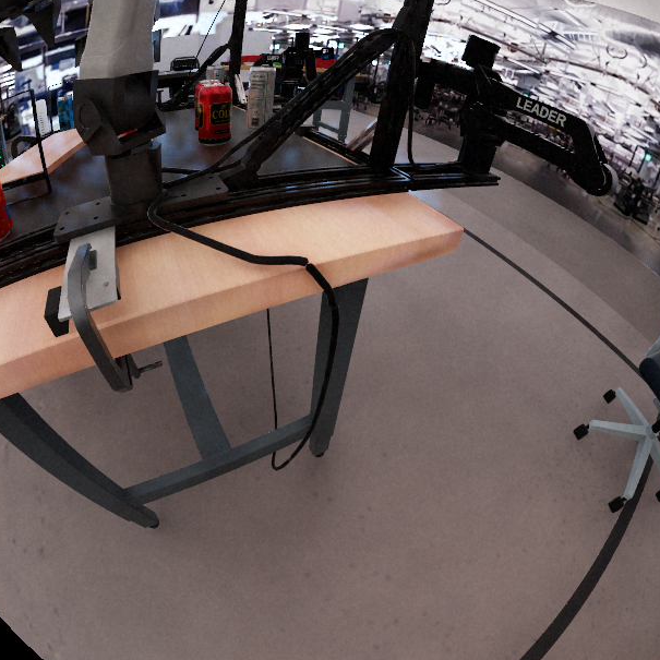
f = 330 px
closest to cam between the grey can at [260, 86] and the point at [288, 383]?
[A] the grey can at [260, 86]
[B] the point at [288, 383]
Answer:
[A]
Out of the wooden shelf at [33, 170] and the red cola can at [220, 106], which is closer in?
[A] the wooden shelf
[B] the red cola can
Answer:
[A]
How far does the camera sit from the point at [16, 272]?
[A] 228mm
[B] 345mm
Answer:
[A]
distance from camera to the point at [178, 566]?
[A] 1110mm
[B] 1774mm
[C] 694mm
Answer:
[C]
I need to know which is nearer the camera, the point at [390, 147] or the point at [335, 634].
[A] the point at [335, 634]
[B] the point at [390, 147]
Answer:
[B]
